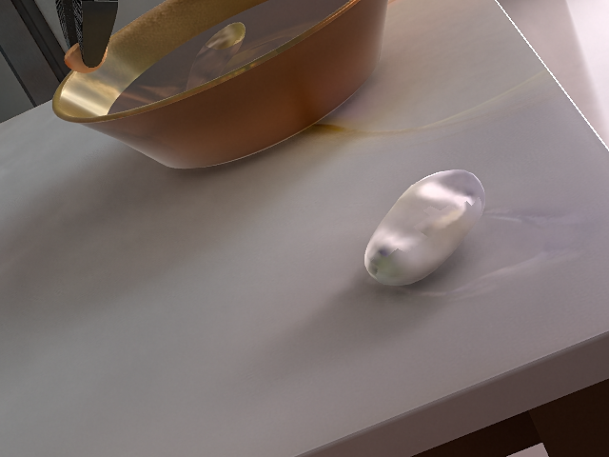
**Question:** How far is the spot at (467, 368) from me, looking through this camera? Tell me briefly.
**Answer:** About 528 mm.

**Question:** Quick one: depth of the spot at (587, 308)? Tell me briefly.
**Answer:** The camera is 526 mm from the spot at (587, 308).

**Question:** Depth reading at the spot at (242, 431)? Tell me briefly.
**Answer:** I'd estimate 565 mm.

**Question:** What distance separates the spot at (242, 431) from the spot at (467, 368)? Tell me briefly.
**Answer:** Just about 118 mm.

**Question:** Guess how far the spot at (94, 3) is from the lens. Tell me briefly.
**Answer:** It's roughly 812 mm from the lens.

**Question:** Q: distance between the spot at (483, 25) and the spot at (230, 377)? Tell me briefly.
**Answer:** I'd say 410 mm.

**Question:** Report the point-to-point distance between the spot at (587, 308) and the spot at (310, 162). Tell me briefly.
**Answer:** I'd say 324 mm.

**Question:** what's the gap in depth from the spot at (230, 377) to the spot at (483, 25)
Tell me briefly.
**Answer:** Roughly 280 mm farther from the camera.

